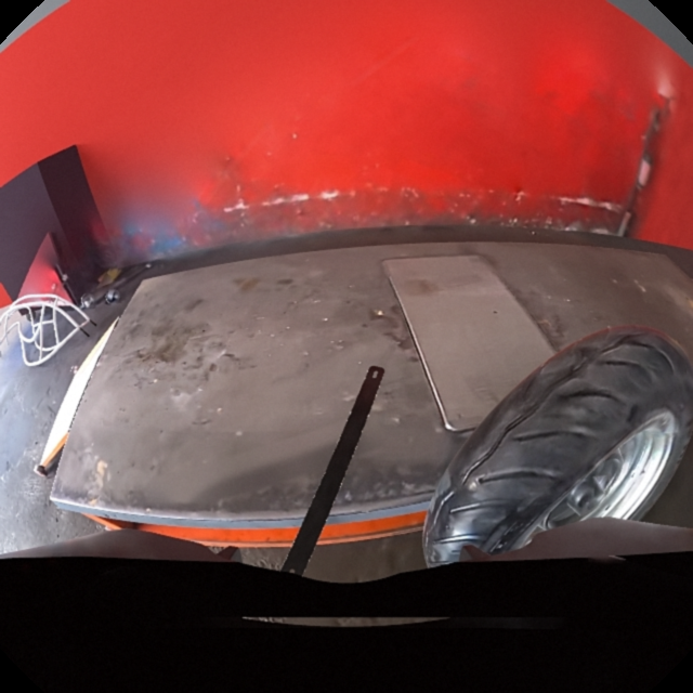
The distance from the fingertips to the spot at 678,454 is 43.1 cm.
Along the gripper's pointing direction, the grey metal sheet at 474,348 lies ahead of the fingertips by 35.3 cm.
Comparing the metal saw blade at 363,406 with the spot at 618,350, the fingertips are nearer to the spot at 618,350.
Depth-wise, along the approach, the spot at 337,559 lies in front of the fingers by 30.0 cm.
